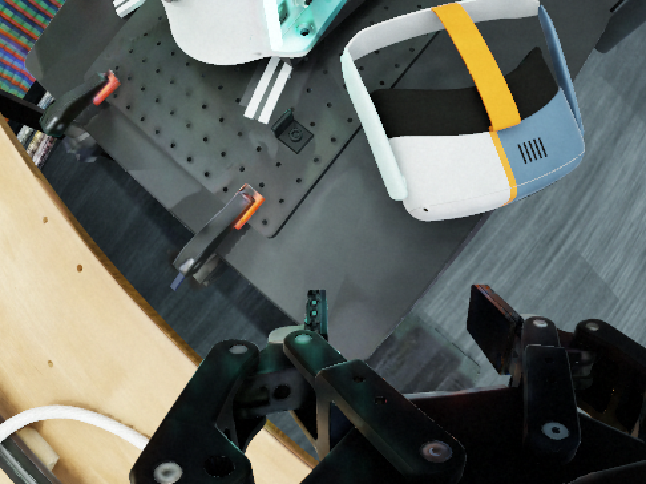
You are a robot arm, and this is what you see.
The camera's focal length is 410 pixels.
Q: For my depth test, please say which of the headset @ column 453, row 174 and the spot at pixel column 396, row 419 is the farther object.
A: Of the headset @ column 453, row 174 and the spot at pixel column 396, row 419, the more distant from the viewpoint is the headset @ column 453, row 174.
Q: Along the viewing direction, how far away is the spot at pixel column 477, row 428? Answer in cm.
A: The spot at pixel column 477, row 428 has a depth from the camera of 7.8 centimetres.
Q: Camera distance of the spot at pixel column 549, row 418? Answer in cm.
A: The z-distance from the camera to the spot at pixel column 549, row 418 is 6.9 centimetres.
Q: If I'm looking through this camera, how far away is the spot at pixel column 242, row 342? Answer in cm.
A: The depth of the spot at pixel column 242, row 342 is 11.2 centimetres.
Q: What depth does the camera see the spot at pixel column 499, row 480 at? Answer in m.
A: The z-distance from the camera to the spot at pixel column 499, row 480 is 0.063 metres.
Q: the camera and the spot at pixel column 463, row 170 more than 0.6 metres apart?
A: no
